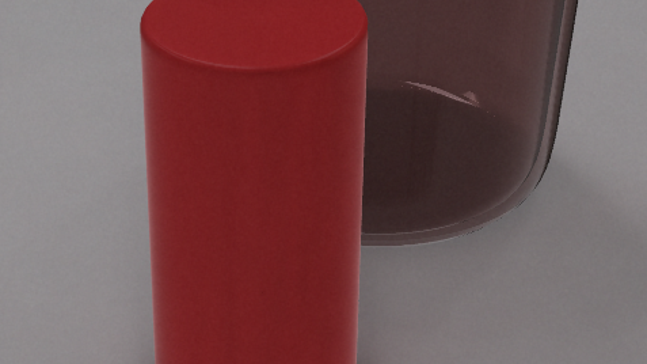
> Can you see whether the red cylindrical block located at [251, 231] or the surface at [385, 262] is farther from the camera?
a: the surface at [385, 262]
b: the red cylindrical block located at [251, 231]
a
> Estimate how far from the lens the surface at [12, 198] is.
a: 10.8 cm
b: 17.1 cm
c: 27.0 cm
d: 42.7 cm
c
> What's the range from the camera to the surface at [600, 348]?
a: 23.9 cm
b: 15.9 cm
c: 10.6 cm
a
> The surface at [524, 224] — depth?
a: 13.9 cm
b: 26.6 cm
b
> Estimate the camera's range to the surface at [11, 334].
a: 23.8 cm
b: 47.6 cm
a
